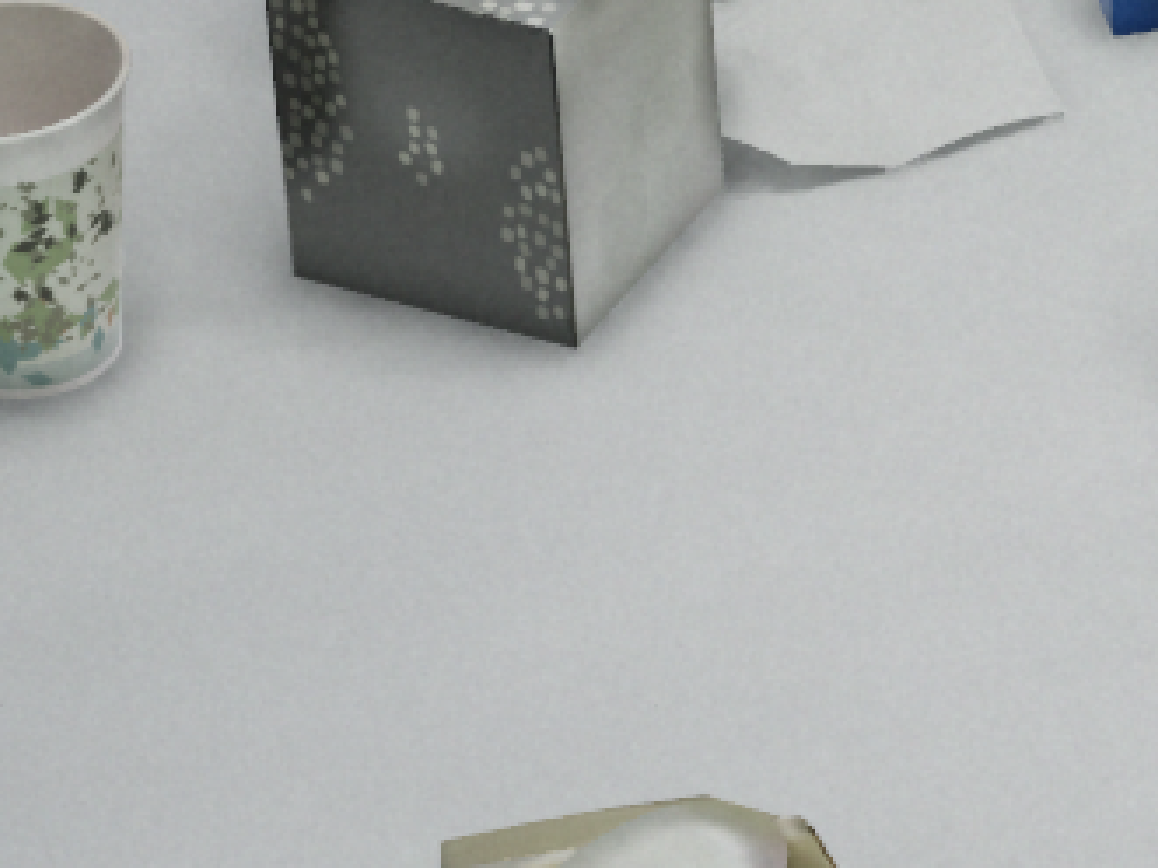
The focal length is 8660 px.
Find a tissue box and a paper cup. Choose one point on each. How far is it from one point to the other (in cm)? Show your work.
Tissue box: pixel (502, 103), depth ≈ 289.9 cm
Paper cup: pixel (43, 243), depth ≈ 288.7 cm
Offset across the image ≈ 15.9 cm
Depth offset = 289.9 − 288.7 = 1.2 cm
Total distance = √(offset across the image² + depth offset²) = √(15.9² + 1.2²) = 15.9 cm
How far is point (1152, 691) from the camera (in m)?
2.773
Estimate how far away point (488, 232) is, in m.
2.932
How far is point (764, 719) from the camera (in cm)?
276.6
